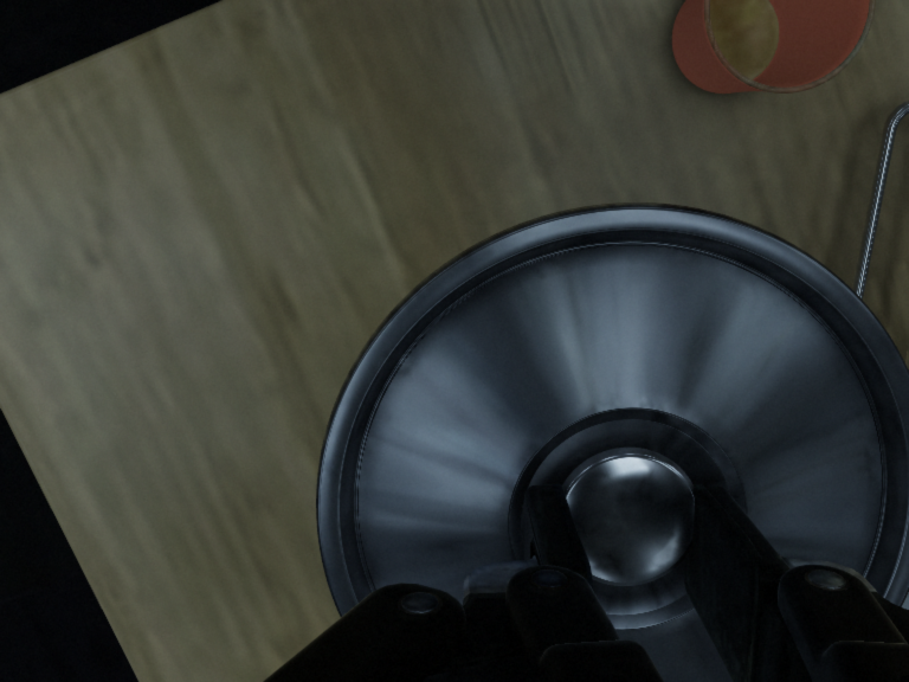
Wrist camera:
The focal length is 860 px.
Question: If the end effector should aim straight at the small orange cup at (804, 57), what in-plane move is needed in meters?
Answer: 0.06 meters to the right and 0.10 meters up.

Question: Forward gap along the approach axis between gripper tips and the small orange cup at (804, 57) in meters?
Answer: Roughly 0.09 meters ahead of the tips.

